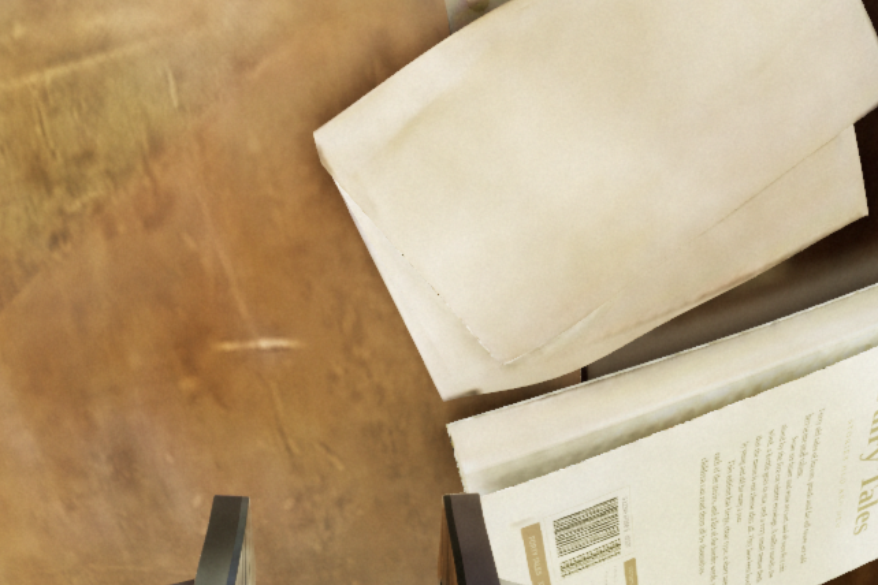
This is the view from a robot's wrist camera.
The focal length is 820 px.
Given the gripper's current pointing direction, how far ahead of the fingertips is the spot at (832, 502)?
About 0.097 m, forward only.
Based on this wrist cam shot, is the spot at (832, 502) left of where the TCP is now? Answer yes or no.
No
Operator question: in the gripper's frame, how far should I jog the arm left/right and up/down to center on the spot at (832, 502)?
Go 0.189 m right and 0.072 m down.
